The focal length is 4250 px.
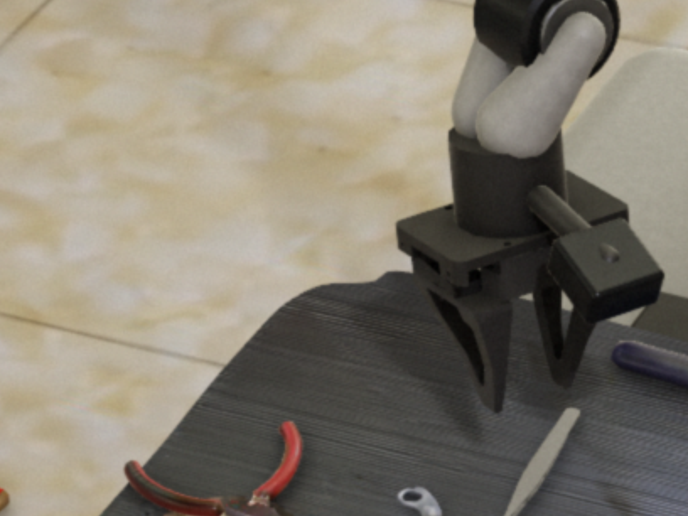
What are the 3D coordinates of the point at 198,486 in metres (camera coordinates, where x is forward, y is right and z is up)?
(2.195, -0.075, -0.118)

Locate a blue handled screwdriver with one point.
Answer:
(624, 354)

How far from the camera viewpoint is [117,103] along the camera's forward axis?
9.857 ft

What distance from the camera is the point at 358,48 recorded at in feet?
10.03

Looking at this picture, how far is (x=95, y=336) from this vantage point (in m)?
2.76

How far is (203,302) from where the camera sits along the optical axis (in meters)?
2.79

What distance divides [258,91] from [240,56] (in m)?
0.05

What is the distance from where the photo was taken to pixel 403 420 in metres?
2.24

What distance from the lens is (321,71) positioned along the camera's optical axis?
3.03 metres

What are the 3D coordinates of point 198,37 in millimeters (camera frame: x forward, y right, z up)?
(3077, -105, 159)

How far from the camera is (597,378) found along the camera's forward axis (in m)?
2.26

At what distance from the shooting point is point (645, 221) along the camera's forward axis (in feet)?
8.14

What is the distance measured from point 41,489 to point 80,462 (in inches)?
1.38

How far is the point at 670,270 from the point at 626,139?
0.14m

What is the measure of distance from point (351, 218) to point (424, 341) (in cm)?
57.9
